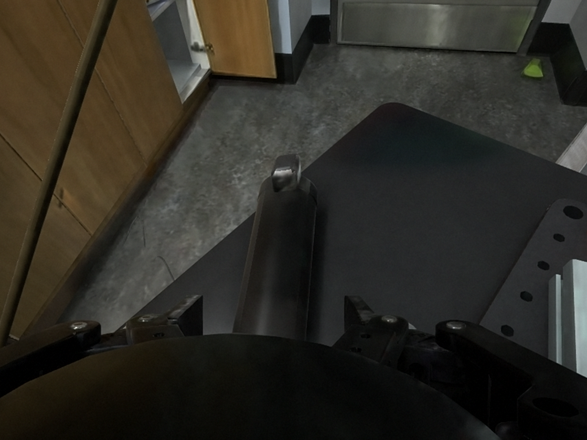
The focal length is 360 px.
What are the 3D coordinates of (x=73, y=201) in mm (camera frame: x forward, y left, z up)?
(1000, 626, 54)

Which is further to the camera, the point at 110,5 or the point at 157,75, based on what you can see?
the point at 157,75

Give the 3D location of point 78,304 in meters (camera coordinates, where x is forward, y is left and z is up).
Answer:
(1.113, 0.681, -0.267)

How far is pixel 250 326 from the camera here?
0.173m

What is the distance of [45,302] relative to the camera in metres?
0.990

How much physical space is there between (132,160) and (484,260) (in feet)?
3.990

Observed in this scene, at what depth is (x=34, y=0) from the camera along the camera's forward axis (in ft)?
2.627

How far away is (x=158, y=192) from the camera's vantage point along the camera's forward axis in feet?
4.532

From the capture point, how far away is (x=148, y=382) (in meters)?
0.021

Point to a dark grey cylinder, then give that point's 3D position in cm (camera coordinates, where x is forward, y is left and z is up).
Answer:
[279, 289], at (18.3, 0.8, -3.6)

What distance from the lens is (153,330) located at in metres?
0.089

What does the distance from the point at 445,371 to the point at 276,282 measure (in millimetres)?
98

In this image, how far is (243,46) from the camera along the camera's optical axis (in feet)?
5.021

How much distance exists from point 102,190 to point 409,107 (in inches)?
41.12

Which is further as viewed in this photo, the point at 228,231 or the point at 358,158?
the point at 228,231

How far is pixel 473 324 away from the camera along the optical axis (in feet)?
0.355

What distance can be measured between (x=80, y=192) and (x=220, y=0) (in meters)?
0.933

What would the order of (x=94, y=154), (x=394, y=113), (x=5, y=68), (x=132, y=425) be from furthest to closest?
(x=94, y=154) > (x=5, y=68) > (x=394, y=113) > (x=132, y=425)
